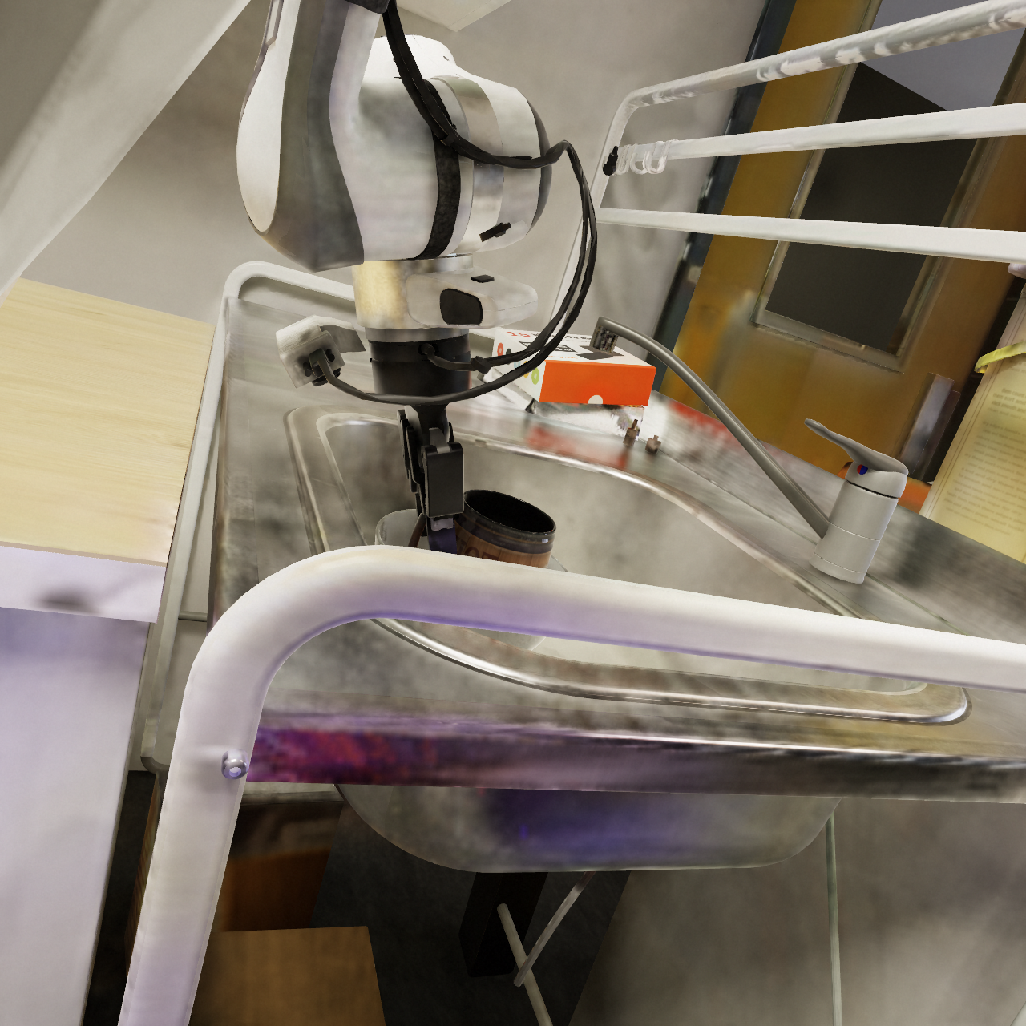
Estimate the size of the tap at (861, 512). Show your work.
True size ≈ 9.1 cm
Opposite edges: (834, 577), (879, 471)
Size in the image = √((879 - 834)² + (577 - 471)²) = 115 px
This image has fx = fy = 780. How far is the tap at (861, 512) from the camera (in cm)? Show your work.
Distance from the camera = focal length × true size / size in the image = 780 × 9.1 / 115 = 61.7 cm
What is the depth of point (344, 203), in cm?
40.0
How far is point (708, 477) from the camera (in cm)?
90.8
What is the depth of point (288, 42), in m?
0.36
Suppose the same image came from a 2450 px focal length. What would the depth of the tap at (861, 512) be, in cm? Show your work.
Distance from the camera = focal length × true size / size in the image = 2450 × 9.1 / 115 = 193.9 cm
